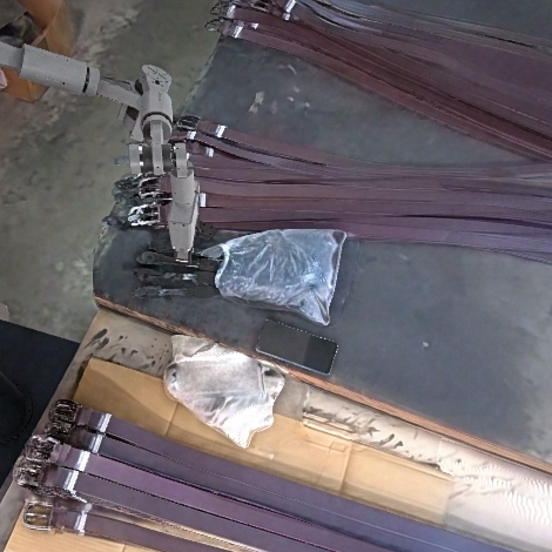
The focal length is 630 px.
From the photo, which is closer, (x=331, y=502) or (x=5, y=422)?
(x=331, y=502)

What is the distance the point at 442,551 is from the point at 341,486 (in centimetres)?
22.3

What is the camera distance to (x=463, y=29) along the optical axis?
183.0cm

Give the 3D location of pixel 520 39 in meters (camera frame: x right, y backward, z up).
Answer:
(0.690, -1.842, 0.667)

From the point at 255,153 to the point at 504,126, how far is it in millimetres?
659

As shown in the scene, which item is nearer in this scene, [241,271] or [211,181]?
[241,271]

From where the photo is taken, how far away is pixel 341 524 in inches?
47.10

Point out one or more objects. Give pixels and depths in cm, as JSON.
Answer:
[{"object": "purple belt", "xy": [309, 533], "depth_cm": 116.6}]

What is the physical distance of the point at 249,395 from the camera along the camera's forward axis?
1279 millimetres

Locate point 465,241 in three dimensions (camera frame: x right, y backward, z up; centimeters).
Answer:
(44.0, -148.6, 8.0)

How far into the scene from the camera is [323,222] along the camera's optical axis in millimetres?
1456

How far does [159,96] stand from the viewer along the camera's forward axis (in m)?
1.142

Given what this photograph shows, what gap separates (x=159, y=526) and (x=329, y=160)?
35.90 inches

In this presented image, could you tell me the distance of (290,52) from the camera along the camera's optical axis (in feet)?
5.514

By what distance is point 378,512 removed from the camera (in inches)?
47.79

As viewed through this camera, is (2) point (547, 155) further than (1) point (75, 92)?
Yes

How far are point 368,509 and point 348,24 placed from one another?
1.225m

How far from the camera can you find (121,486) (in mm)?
1133
